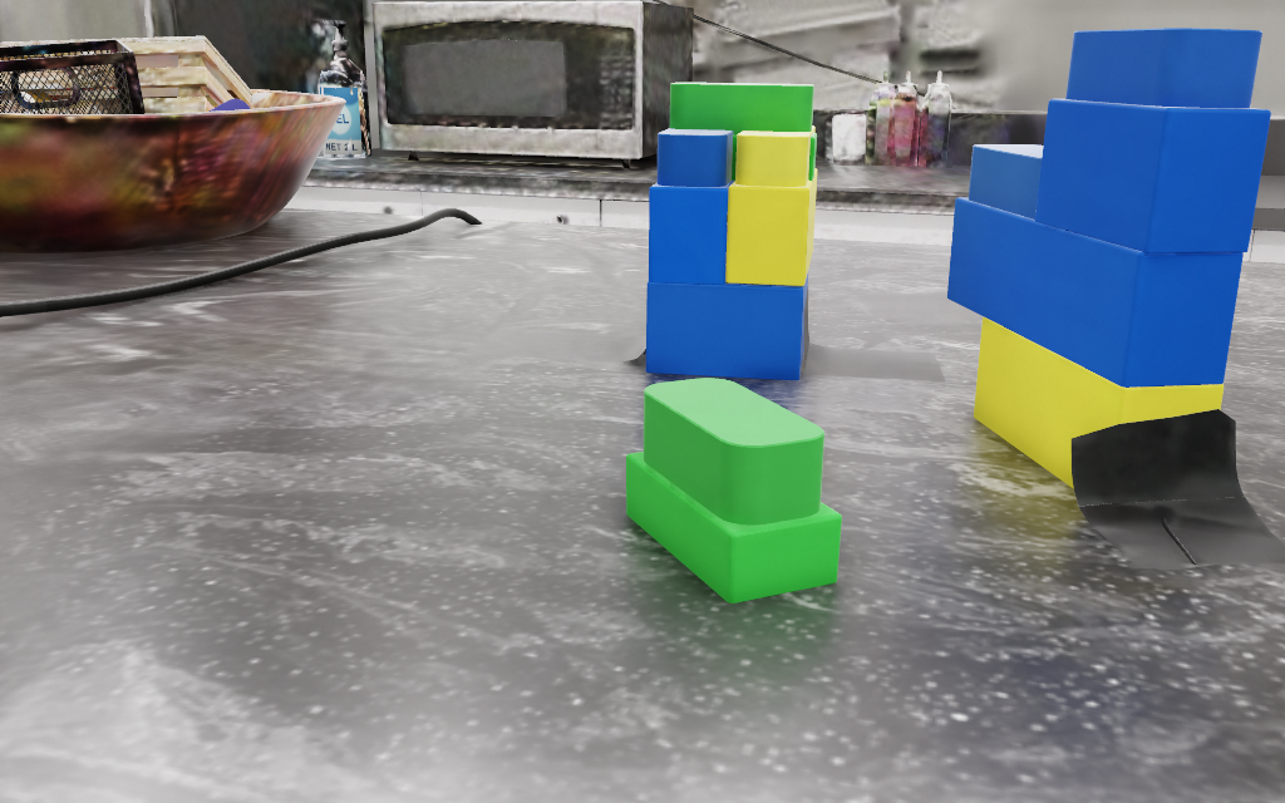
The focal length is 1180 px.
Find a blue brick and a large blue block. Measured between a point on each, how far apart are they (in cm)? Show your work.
Blue brick: at (677, 340), depth ~ 48.1 cm
Large blue block: at (1097, 313), depth ~ 34.4 cm
Difference in the image plane ~ 11.9 cm
Depth difference = 48.1 - 34.4 = 13.7 cm
Distance = sqrt(difference in the image plane**2 + depth difference**2) = sqrt(11.9**2 + 13.7**2) = 18.1 cm
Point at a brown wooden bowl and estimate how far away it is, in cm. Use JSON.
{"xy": [261, 153], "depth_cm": 76.1}
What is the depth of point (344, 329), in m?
0.56
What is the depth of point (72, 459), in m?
0.38
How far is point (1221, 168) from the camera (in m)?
0.32
